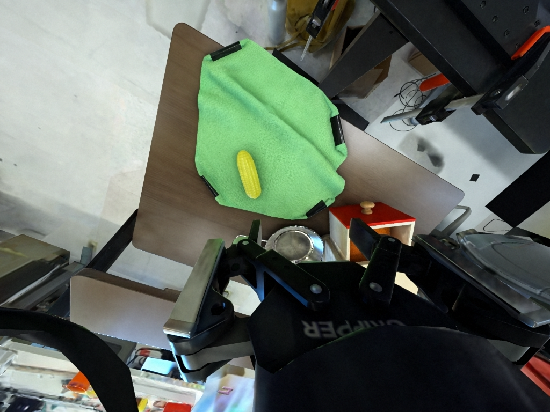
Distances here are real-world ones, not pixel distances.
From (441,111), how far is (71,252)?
2134mm

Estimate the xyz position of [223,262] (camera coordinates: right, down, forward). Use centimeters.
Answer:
(-3.3, 3.6, 10.4)

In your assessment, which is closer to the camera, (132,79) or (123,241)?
(123,241)

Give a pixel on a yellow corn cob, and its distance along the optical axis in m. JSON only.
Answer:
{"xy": [245, 157], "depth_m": 0.288}

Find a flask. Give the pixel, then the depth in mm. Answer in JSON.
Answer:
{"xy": [275, 28], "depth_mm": 673}

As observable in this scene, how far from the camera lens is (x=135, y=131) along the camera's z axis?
0.931 metres

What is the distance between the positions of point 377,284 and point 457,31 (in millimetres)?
365

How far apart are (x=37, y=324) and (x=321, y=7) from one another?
401mm

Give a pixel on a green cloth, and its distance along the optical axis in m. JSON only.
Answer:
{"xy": [310, 154], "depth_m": 0.307}

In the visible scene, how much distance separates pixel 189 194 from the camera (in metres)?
0.344

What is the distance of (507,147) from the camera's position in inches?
38.71

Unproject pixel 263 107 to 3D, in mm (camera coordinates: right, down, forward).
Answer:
(-19, -167, 276)

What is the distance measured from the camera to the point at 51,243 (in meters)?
1.209

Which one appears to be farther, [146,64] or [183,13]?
[146,64]

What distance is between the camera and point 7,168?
1002 mm

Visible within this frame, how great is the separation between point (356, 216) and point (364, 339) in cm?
29.3

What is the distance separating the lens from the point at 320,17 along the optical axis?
0.251m

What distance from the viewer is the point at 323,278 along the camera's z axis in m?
0.084

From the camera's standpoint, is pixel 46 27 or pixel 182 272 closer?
pixel 46 27

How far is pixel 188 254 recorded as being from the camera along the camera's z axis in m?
0.402
